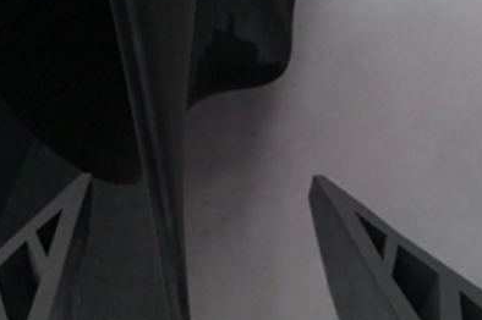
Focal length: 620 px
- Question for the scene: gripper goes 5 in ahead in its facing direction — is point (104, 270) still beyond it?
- No
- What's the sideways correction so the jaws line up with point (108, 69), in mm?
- The lateral move that lines the hand up with point (108, 69) is 24 mm to the left.
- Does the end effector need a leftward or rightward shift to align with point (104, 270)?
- With the gripper as reference, point (104, 270) sits to the left.
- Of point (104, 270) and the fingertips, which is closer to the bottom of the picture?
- Point (104, 270) is closer to the bottom edge than the fingertips.
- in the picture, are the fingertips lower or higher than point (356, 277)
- In the picture, the fingertips appear higher than point (356, 277).
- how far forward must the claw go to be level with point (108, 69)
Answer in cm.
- The forward distance from the fingertips along the tool axis to point (108, 69) is 13.4 cm.
